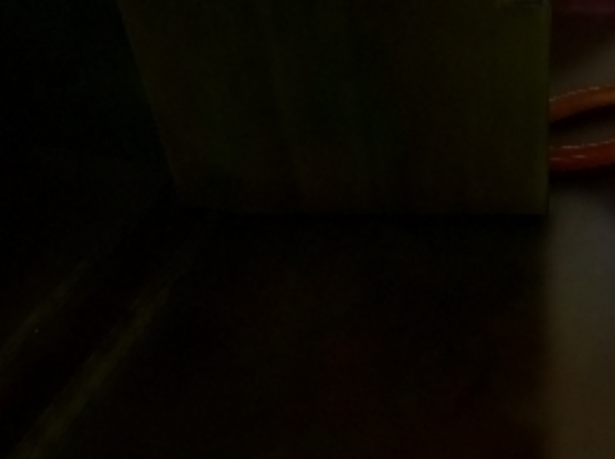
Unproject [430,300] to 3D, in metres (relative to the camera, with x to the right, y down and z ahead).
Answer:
(0.045, 0.025, 0.307)

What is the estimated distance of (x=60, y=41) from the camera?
35.7cm

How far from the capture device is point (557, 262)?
0.309 metres

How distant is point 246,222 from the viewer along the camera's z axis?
14.08 inches

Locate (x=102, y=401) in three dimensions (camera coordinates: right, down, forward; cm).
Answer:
(-6.5, 5.5, 30.1)

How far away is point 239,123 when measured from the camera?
0.326m

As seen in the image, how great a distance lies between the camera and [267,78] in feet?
1.016

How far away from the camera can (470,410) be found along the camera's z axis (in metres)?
0.270

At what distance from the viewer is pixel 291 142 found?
32.7cm

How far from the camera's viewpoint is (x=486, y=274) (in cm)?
31.2

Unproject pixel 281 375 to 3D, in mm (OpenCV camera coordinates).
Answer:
(-7, 48, 295)

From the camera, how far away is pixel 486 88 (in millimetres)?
292
